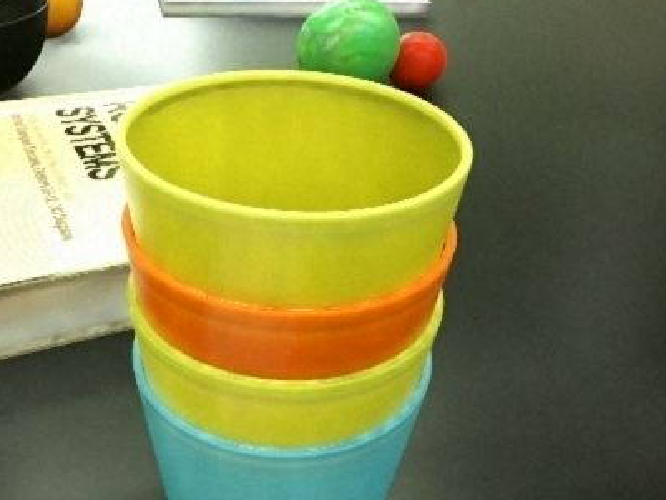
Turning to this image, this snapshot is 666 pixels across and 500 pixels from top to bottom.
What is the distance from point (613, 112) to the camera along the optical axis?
60.3 cm

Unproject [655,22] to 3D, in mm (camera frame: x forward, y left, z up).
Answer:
(853, -359, 254)

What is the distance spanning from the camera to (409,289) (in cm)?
15.5

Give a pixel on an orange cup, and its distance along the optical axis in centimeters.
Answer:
(231,321), 14.8 centimeters

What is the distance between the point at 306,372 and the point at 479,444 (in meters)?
0.154

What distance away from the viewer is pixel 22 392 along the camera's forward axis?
11.51 inches

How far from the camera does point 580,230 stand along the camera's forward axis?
0.437 meters

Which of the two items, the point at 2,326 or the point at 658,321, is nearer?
the point at 2,326

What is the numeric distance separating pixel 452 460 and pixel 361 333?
0.482 ft

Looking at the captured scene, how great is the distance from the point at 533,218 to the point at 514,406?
164 millimetres

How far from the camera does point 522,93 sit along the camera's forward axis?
62.4cm

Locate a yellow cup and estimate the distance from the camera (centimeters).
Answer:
(342, 170), 20.9 centimeters

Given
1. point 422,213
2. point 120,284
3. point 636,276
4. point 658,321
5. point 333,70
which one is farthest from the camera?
point 333,70

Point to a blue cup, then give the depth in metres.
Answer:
(293, 495), 0.176 metres

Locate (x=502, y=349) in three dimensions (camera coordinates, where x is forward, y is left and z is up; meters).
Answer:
(0.339, -0.075, -0.044)

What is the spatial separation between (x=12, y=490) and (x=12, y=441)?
0.023 m

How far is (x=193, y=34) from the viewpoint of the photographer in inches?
27.40

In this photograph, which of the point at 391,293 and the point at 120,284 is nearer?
the point at 391,293

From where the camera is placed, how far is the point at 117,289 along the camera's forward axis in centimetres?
31.8

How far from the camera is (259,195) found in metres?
0.213
